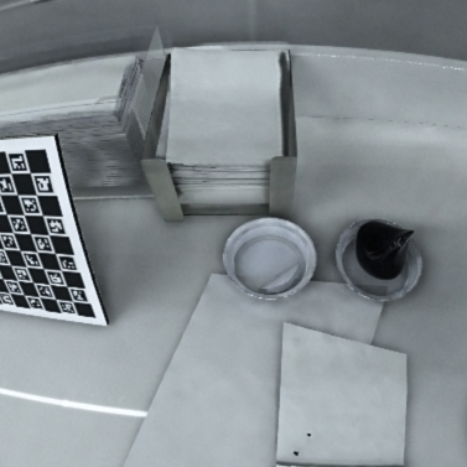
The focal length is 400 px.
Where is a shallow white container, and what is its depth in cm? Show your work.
Location: (292, 252)
Edge pixels: (223, 258), (317, 258)
Apparent span = 317 - 223 = 94 px
Actual span ≈ 9.4 cm
Distance from the camera = focal length * actual span / apparent span = 400 * 9.4 / 94 = 40.0 cm
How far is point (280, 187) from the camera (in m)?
0.379
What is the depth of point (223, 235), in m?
0.431
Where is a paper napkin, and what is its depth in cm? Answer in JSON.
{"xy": [228, 452], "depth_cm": 32.8}
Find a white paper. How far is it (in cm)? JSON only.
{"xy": [332, 427], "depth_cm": 33.1}
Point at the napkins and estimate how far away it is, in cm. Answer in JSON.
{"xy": [209, 94], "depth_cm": 39.6}
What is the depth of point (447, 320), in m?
0.378
